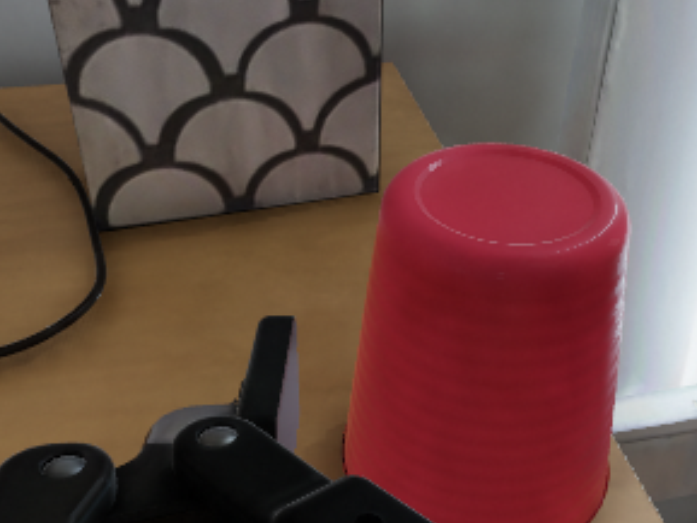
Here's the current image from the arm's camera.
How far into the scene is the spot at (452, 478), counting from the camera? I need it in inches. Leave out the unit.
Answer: 7.8
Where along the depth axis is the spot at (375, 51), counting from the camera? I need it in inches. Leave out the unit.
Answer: 12.6
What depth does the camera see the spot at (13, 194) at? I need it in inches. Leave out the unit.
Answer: 14.0
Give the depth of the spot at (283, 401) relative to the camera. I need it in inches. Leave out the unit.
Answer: 5.0
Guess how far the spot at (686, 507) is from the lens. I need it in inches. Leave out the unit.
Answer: 33.0
